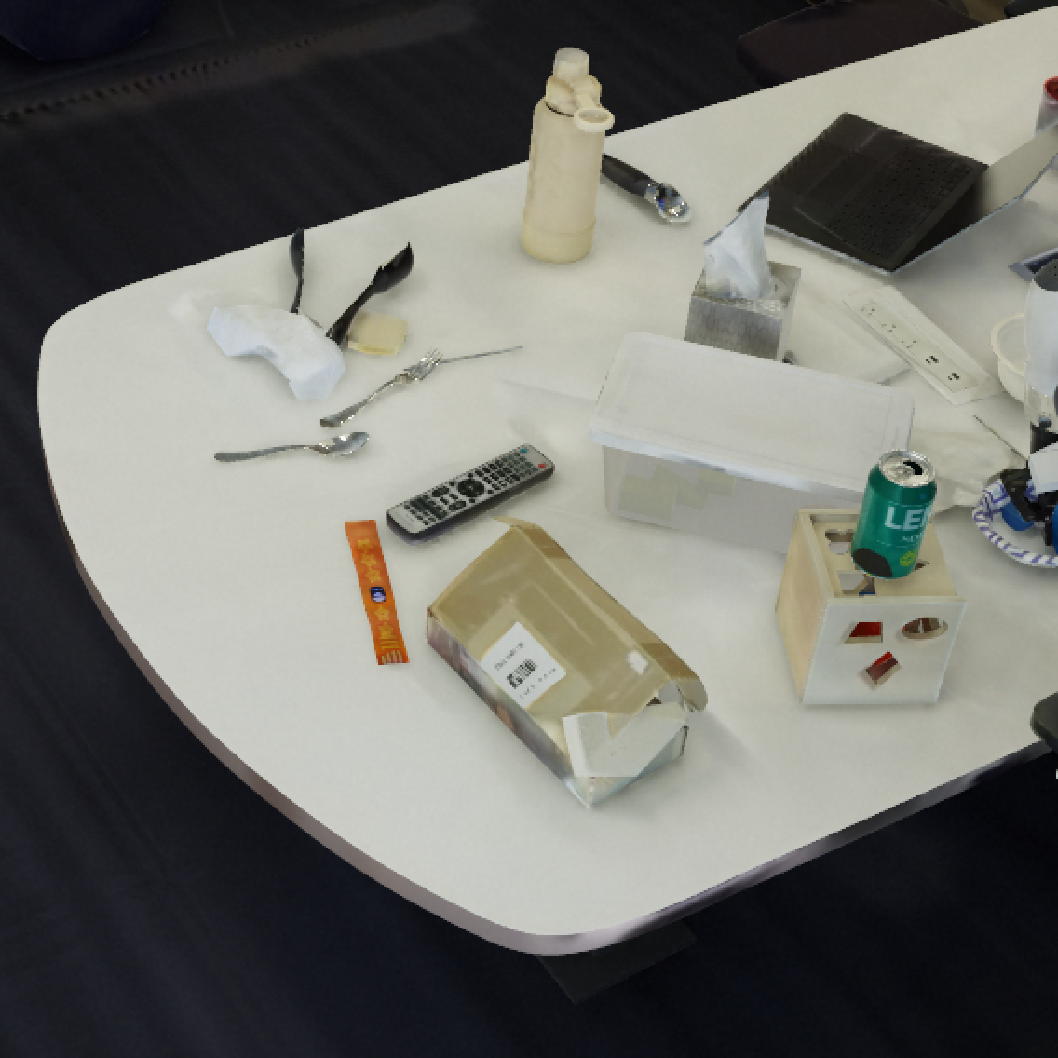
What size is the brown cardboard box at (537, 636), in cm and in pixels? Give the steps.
Actual span ≈ 27.6 cm
Opposite edges: (467, 566), (666, 765)
Apparent span = √((666 − 467)² + (765 − 566)²) = 281 px
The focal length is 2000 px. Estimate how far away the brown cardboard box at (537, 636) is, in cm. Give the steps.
Distance from the camera = focal length × actual span ÷ apparent span = 2000 × 27.6 ÷ 281 = 196.4 cm
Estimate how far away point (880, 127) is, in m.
2.844
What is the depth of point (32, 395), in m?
3.402
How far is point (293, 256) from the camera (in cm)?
242.0
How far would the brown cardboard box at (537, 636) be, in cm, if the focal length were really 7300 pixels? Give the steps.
Distance from the camera = focal length × actual span ÷ apparent span = 7300 × 27.6 ÷ 281 = 717.0 cm
